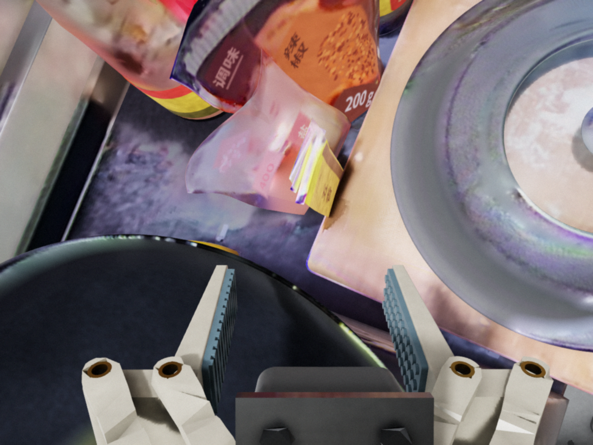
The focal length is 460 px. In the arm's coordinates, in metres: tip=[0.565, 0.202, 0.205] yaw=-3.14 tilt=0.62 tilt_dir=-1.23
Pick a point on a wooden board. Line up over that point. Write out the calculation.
Wooden board: at (361, 199)
Going straight down, the gripper lands at: (363, 283)
Error right in the picture ≈ -0.001 m
Error up in the picture ≈ 0.078 m
Picture right, in the arm's axes = (cos(yaw), sin(yaw)) = (cos(-3.14), sin(-3.14)) = (-1.000, -0.002)
Picture up, in the arm's axes = (-sin(yaw), cos(yaw)) = (0.002, -1.000)
Move = error right × picture right + error up × picture up = -0.001 × (-1.000, -0.002) + 0.078 × (0.002, -1.000) = (0.001, -0.078) m
Goal = tip + move = (0.565, 0.202) + (0.001, -0.078) = (0.566, 0.124) m
Length of the move = √(0.001² + (-0.078)²) = 0.078 m
Lined up before the move (within 0.02 m)? 0.078 ≥ 0.02, so no
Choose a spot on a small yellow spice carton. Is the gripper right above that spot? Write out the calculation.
Small yellow spice carton: at (312, 186)
Going straight down, the gripper lands at: (363, 283)
Error right in the picture ≈ -0.029 m
Error up in the picture ≈ 0.072 m
Picture right, in the arm's axes = (cos(yaw), sin(yaw)) = (cos(-3.14), sin(-3.14)) = (-1.000, -0.002)
Picture up, in the arm's axes = (-sin(yaw), cos(yaw)) = (0.002, -1.000)
Move = error right × picture right + error up × picture up = -0.029 × (-1.000, -0.002) + 0.072 × (0.002, -1.000) = (0.029, -0.072) m
Goal = tip + move = (0.565, 0.202) + (0.029, -0.072) = (0.594, 0.130) m
Length of the move = √(0.029² + (-0.072)²) = 0.078 m
Lined up (within 0.02 m)? 0.078 ≥ 0.02, so no
